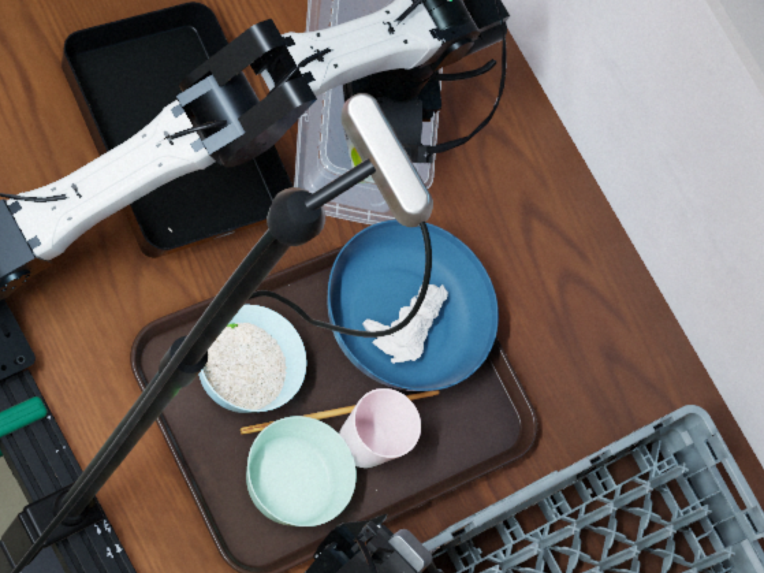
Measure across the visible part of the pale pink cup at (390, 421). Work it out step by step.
True span ≈ 8.2 cm
Edge pixels: (347, 444), (415, 408)
Span in pixels = √((415 − 347)² + (444 − 408)²) = 77 px
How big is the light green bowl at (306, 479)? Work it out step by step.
True span ≈ 11.6 cm
Edge pixels: (300, 417), (300, 526)
Span in pixels = 526 − 417 = 109 px
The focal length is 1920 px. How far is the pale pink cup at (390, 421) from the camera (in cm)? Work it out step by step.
Depth = focal length × true span / span in pixels = 1920 × 8.2 / 77 = 204.5 cm
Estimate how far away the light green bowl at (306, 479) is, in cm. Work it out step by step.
Depth = focal length × true span / span in pixels = 1920 × 11.6 / 109 = 204.3 cm
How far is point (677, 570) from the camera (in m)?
2.197
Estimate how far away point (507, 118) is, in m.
2.322
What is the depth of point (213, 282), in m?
2.108
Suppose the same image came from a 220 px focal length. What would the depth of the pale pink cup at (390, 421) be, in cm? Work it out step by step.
Depth = focal length × true span / span in pixels = 220 × 8.2 / 77 = 23.4 cm
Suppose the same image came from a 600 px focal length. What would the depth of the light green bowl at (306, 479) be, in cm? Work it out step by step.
Depth = focal length × true span / span in pixels = 600 × 11.6 / 109 = 63.9 cm
